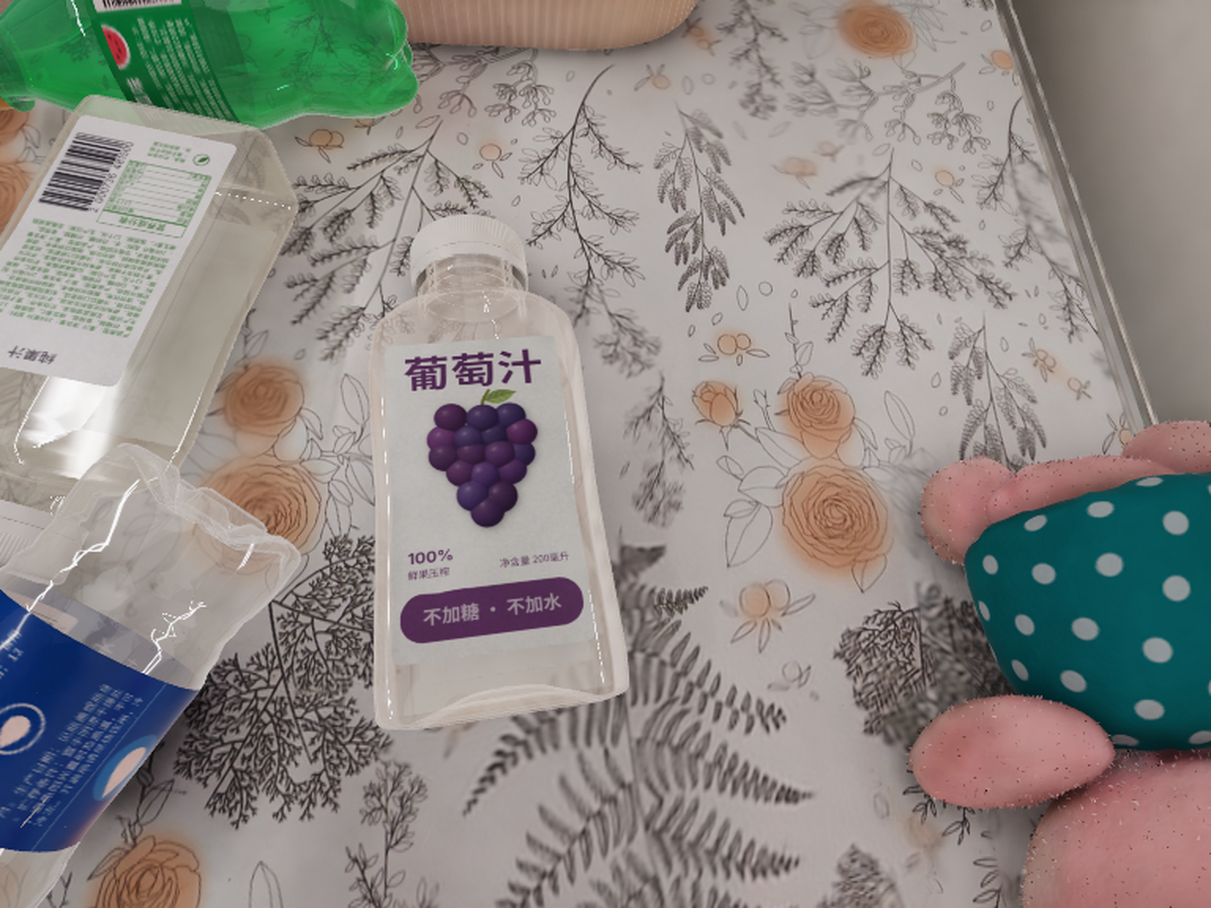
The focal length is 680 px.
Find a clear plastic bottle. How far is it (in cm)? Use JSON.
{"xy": [481, 497], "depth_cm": 18.9}
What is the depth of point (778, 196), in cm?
29.3
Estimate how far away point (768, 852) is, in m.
0.198
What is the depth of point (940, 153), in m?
0.312
